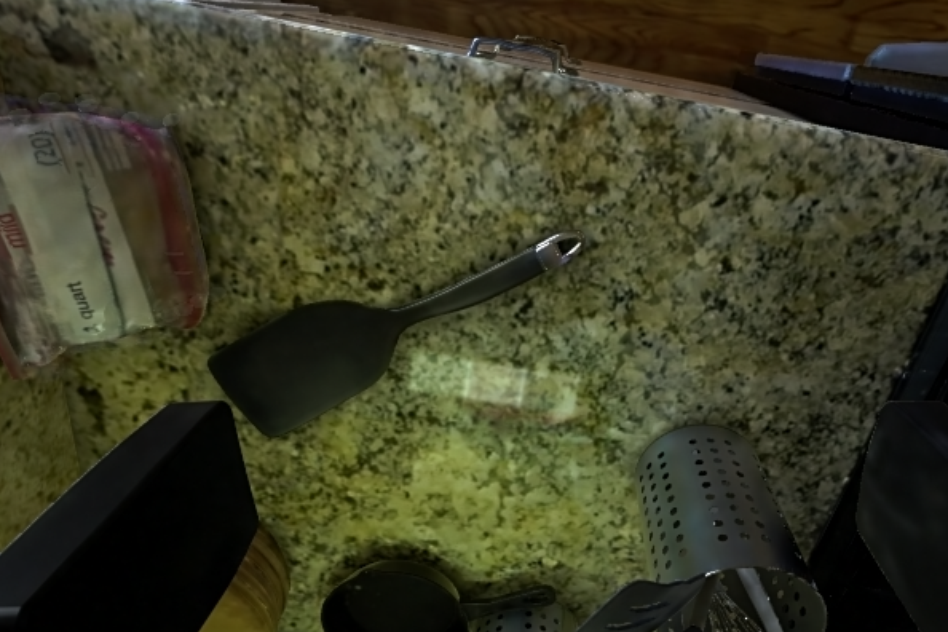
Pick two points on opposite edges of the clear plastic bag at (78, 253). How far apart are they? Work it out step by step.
Physical size ≈ 17.7 cm
Endpoints: (38, 99), (104, 349)
Size in pixels = √((104 - 38)² + (349 - 99)²) = 259 px
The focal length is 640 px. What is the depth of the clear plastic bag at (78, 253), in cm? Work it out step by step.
Depth = focal length · physical size / size in pixels = 640 · 17.7 / 259 = 43.7 cm
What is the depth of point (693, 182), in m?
0.492
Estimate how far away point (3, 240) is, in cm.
43.6
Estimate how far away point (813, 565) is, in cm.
66.9
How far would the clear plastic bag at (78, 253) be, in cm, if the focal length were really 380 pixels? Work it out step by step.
Depth = focal length · physical size / size in pixels = 380 · 17.7 / 259 = 26.0 cm
